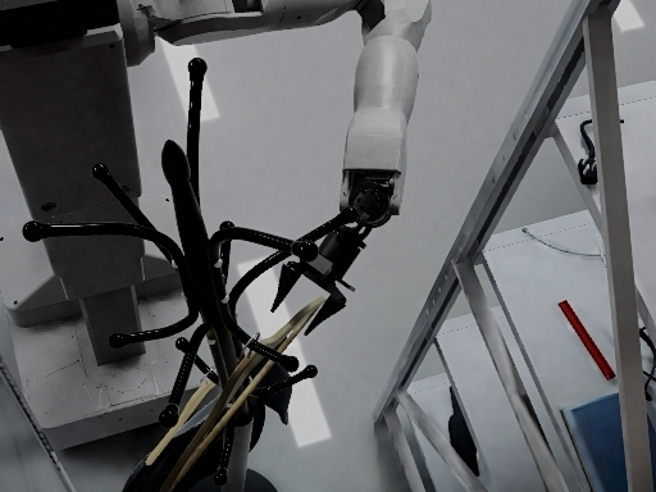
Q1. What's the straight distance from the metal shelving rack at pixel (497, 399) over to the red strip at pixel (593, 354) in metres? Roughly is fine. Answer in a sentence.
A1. The real-world distance between the metal shelving rack at pixel (497, 399) and the red strip at pixel (593, 354) is approximately 0.4 m.

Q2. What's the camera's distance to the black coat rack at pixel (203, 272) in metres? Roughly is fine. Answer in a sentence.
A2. The black coat rack at pixel (203, 272) sits 1.2 m from the camera.

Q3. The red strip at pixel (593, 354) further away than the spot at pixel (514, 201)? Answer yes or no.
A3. no

